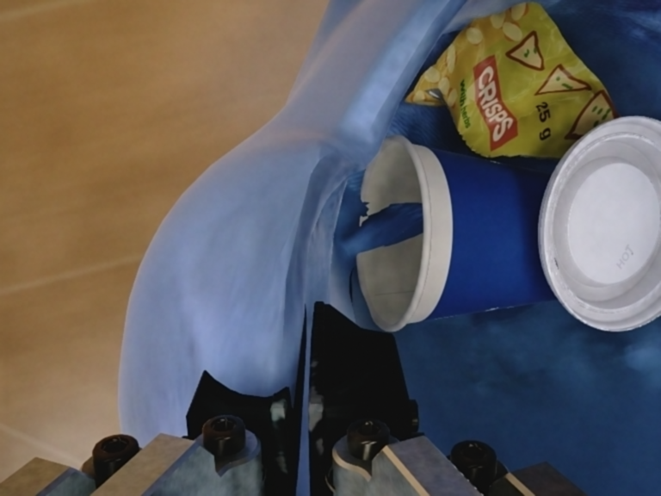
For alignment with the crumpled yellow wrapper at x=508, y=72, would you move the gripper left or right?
Right for the crumpled yellow wrapper at x=508, y=72.
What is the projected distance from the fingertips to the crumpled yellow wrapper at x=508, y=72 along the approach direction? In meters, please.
Approximately 0.171 meters.
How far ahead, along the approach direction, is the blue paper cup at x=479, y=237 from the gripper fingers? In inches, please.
Something like 4.9 inches.
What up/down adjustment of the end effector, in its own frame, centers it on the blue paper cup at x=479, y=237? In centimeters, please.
It's 2.0 centimeters down in the gripper's frame.
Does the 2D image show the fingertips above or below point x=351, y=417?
The fingertips appear above point x=351, y=417 in the 2D image.
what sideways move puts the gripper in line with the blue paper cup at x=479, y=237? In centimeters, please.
6.5 centimeters to the right, more or less.
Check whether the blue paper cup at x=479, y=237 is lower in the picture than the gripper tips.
No.
